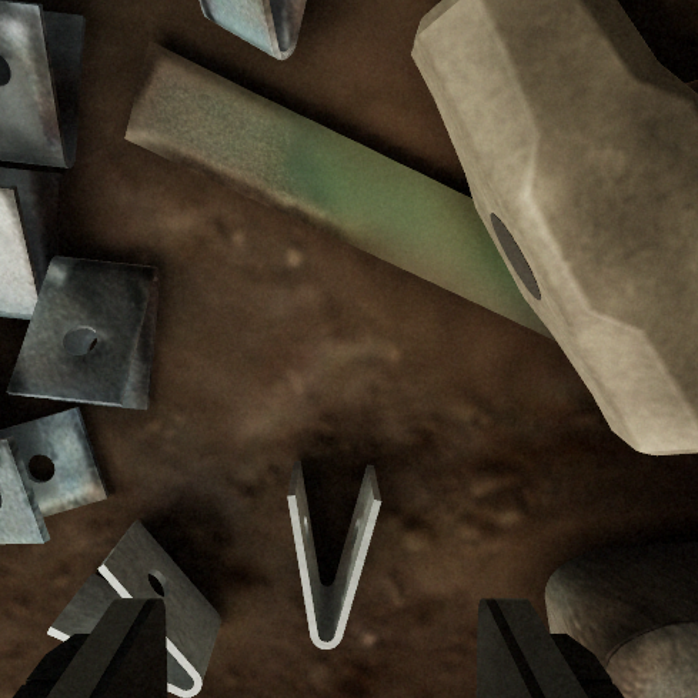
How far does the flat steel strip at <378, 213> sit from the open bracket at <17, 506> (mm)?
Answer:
124 mm
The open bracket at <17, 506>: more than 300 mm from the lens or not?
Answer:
nope
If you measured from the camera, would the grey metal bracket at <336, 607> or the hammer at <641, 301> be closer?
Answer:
the hammer
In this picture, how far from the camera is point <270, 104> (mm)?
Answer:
170 mm
